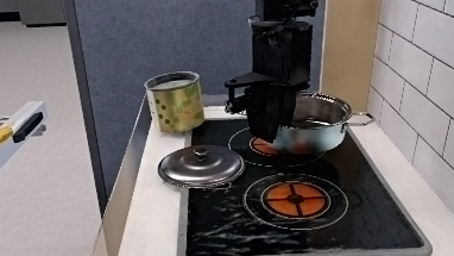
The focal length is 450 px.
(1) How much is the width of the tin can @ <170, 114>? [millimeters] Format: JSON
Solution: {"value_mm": 63}
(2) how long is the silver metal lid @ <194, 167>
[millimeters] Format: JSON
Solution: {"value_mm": 90}
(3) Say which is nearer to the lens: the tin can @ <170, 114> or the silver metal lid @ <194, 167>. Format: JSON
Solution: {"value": "silver metal lid"}
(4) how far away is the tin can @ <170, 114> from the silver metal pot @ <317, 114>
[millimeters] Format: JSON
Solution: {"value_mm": 169}
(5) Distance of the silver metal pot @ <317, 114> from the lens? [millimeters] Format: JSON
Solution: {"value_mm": 493}
